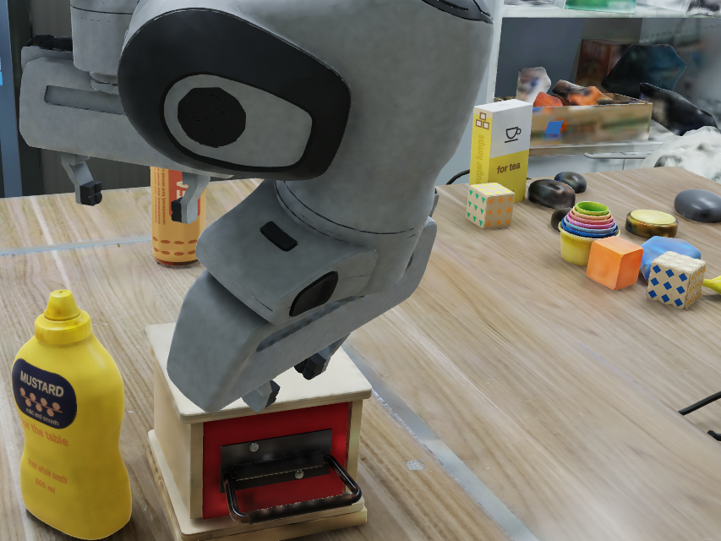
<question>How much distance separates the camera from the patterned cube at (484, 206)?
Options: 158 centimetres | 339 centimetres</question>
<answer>158 centimetres</answer>
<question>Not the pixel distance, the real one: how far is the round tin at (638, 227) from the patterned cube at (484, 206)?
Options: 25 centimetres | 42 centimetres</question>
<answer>25 centimetres</answer>
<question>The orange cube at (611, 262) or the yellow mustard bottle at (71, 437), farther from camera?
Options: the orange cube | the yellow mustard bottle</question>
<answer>the orange cube</answer>
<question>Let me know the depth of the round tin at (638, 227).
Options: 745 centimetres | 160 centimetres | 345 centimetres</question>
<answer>160 centimetres</answer>
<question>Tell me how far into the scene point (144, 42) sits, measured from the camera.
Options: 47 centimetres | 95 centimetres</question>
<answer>47 centimetres</answer>
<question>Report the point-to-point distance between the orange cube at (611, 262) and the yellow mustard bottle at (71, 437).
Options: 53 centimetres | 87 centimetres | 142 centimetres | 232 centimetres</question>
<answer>87 centimetres</answer>
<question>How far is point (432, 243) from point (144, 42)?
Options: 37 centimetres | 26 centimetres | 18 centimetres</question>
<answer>26 centimetres</answer>
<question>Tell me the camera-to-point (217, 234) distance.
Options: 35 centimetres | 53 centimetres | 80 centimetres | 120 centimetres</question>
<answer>53 centimetres</answer>
